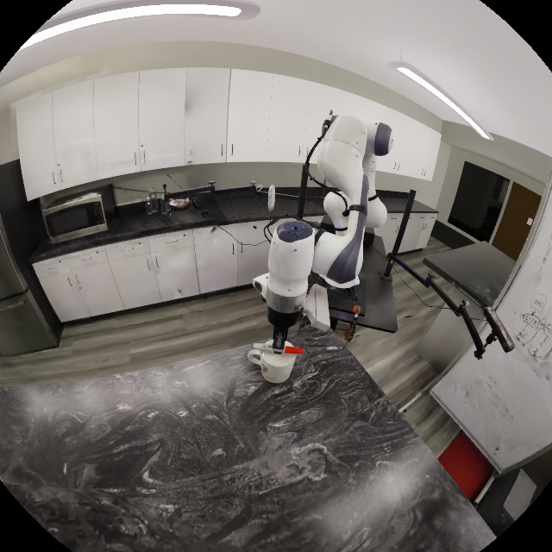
How far off is the microwave at (88, 203) from whoever took this picture?
a. 249.0 centimetres b. 148.4 centimetres c. 417.8 centimetres d. 701.2 centimetres
Answer:
b
depth of the white mug at (278, 371)
a. 60.7 centimetres b. 32.8 centimetres c. 17.8 centimetres d. 9.6 centimetres
Answer:
a
Can you tell how far the spot at pixel (365, 265) is from the camera?
a. 261.7 centimetres b. 126.2 centimetres
Answer:
b
Camera-wise, the spot at pixel (268, 385) or the spot at pixel (382, 153), which is closer?
a. the spot at pixel (268, 385) b. the spot at pixel (382, 153)
Answer:
b
Estimate how far from the lens the spot at pixel (189, 413) is.
a. 93.6 centimetres b. 54.2 centimetres
Answer:
b
